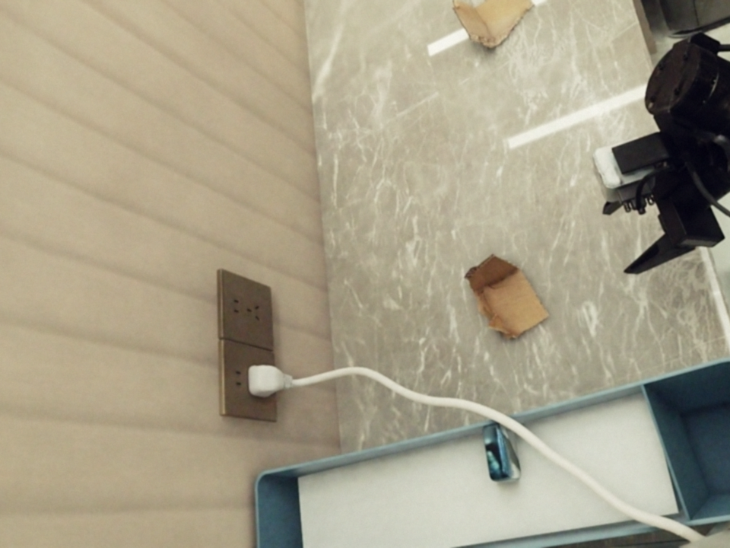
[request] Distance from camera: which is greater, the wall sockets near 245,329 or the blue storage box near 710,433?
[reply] The wall sockets.
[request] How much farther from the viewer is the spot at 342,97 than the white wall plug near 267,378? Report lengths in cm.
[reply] 30.9 centimetres.
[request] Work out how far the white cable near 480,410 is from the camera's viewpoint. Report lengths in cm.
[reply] 62.2 centimetres.
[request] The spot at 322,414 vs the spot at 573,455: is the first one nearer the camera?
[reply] No.
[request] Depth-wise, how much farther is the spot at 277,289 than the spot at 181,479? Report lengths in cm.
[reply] 22.4 centimetres.
